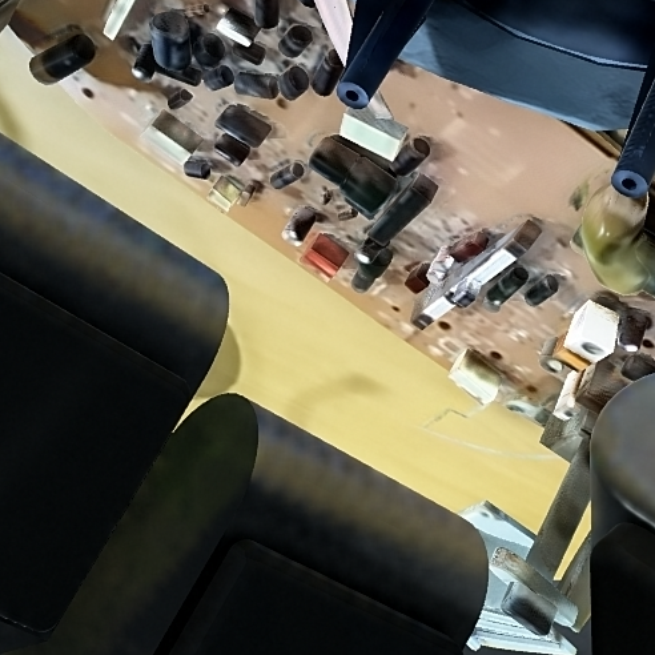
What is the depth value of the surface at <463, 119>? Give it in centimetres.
31.4
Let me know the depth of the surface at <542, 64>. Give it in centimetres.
26.3
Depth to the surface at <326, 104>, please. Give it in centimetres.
33.0
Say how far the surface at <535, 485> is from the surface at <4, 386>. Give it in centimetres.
36.4
